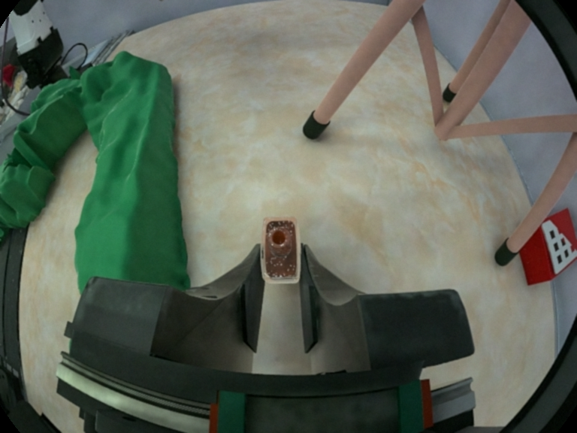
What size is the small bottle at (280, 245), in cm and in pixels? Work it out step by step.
True span ≈ 3.7 cm
Opposite edges: (280, 216), (280, 283)
Apparent span = 283 − 216 = 67 px
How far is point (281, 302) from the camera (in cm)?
17.1
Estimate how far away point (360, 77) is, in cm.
14.5
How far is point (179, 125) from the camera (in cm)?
24.2
